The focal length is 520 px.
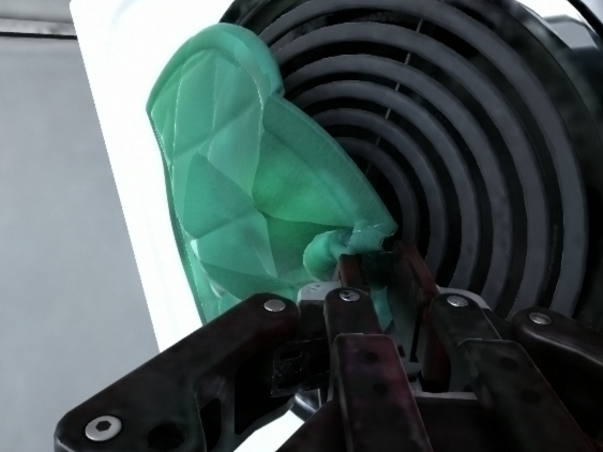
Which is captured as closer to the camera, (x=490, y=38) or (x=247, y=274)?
(x=490, y=38)

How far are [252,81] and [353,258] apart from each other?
70 millimetres

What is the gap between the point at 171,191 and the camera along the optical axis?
12.10 inches

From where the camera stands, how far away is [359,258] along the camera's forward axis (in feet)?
0.49

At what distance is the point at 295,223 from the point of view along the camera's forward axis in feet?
0.54

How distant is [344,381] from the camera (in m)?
0.09

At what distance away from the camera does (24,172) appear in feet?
1.68

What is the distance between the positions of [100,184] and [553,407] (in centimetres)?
55.9

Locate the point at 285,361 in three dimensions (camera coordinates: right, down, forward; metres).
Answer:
(-0.004, 0.030, 0.118)

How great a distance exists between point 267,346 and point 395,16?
0.518 ft

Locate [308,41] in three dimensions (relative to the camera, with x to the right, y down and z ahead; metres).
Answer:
(0.003, -0.079, 0.221)

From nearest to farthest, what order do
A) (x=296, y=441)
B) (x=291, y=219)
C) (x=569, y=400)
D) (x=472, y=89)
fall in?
(x=296, y=441) → (x=569, y=400) → (x=291, y=219) → (x=472, y=89)

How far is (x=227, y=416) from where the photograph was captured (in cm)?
10.5

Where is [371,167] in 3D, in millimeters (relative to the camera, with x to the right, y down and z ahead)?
(30, -25, 223)

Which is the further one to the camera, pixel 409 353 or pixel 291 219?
pixel 291 219

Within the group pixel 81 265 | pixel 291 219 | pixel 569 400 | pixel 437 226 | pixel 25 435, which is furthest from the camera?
pixel 81 265

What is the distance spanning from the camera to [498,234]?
0.19 m

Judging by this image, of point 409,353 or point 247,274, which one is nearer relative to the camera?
point 409,353

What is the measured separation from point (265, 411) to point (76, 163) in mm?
507

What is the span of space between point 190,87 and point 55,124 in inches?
15.41

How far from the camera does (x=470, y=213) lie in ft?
0.64

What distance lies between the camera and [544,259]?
0.18 meters

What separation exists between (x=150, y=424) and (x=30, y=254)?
0.49 meters
